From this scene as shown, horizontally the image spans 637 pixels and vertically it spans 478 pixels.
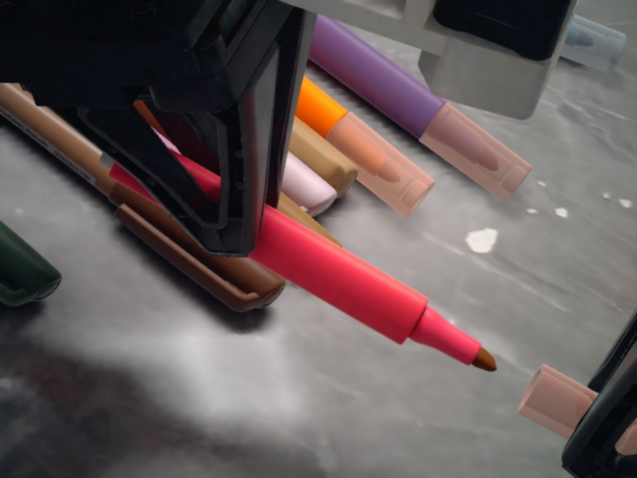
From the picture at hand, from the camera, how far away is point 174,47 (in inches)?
21.19

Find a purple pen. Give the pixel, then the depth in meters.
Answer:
(368, 64), 0.753 meters

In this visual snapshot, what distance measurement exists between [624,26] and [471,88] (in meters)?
0.290

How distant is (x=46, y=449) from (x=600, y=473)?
0.152 meters

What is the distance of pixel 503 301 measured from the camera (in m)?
0.733

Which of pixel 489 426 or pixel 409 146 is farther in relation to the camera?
pixel 409 146

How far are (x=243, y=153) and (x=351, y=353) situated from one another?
119 millimetres

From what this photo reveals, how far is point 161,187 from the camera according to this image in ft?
2.060

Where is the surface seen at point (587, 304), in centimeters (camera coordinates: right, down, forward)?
(8.7, 2.1, 74.6)

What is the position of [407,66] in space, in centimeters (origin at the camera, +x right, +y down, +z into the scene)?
(3.0, -5.8, 78.0)

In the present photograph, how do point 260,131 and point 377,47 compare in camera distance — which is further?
point 377,47

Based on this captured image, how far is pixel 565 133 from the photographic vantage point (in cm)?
79.0

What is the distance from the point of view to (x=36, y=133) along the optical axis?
0.691 m

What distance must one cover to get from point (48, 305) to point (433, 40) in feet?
0.549

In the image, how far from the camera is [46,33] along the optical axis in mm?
552

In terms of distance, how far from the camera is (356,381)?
2.265 feet

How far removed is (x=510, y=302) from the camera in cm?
73.4

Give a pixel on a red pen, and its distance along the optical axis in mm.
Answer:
(388, 306), 636 mm
